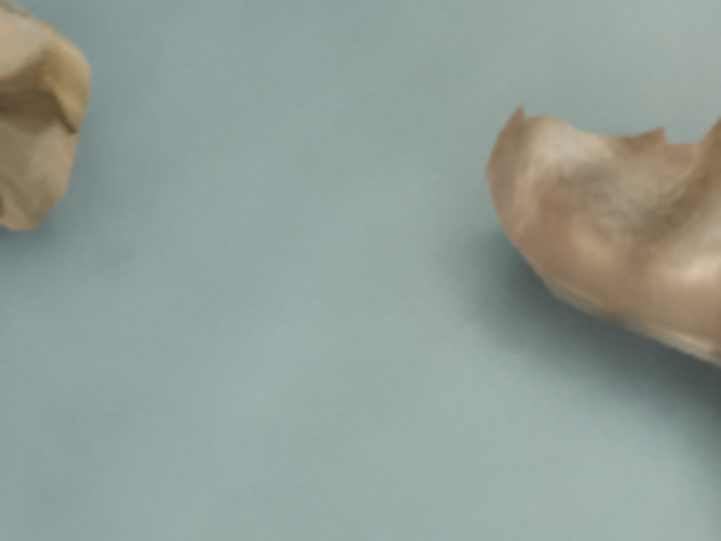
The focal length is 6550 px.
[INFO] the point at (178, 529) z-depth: 59.7 cm
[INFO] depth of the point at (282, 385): 60.9 cm
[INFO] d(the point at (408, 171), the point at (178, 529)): 5.1 cm
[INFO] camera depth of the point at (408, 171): 62.9 cm
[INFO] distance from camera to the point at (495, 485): 59.6 cm
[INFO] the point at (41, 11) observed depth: 65.5 cm
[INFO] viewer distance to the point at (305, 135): 63.5 cm
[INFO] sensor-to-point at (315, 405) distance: 60.7 cm
